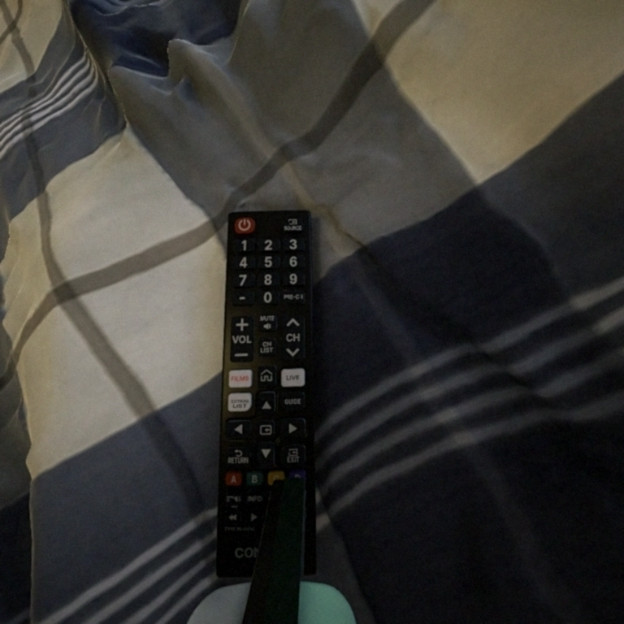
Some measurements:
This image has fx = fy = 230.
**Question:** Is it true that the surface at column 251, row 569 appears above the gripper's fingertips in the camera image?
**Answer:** No.

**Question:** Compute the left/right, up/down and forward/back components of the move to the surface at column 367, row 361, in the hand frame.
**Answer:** Right: 35 mm; up: 40 mm; forward: 32 mm.

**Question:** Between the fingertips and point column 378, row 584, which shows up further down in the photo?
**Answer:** Point column 378, row 584.

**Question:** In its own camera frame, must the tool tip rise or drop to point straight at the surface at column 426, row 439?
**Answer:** Up.

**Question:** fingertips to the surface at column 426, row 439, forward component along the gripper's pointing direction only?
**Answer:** Around 18 mm.

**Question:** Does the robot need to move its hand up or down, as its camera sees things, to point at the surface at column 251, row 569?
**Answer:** Down.

